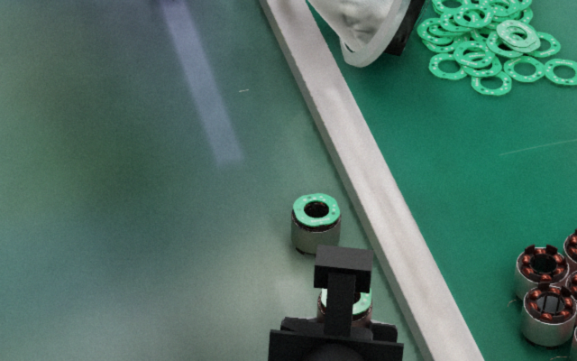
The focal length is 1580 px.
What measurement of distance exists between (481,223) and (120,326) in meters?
0.342

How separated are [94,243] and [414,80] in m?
0.375

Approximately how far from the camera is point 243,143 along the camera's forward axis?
154.6cm

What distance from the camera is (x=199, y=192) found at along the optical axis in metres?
1.494

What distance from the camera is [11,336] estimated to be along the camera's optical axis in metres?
1.356

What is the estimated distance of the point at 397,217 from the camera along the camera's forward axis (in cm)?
144.1

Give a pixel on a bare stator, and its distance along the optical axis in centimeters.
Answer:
(550, 320), 130.6 centimeters

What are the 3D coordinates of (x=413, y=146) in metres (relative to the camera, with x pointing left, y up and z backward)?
(-0.120, 0.033, -1.518)

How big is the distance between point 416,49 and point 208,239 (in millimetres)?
334

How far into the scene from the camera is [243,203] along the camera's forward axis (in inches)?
58.42

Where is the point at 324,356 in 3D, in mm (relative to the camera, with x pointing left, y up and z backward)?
(-27, -131, -1176)

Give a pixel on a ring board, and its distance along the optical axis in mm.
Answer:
[460,11], 1654 mm

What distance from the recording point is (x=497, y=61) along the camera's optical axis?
5.281 feet

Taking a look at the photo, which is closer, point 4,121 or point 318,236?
point 318,236

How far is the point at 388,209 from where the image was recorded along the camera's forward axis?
57.03 inches

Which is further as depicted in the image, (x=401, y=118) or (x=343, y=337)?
(x=401, y=118)

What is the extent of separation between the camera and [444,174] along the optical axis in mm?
1489

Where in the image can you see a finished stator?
(319, 212)

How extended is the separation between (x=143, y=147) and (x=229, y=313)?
236mm

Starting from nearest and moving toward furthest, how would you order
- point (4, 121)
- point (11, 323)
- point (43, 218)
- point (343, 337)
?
1. point (343, 337)
2. point (11, 323)
3. point (43, 218)
4. point (4, 121)
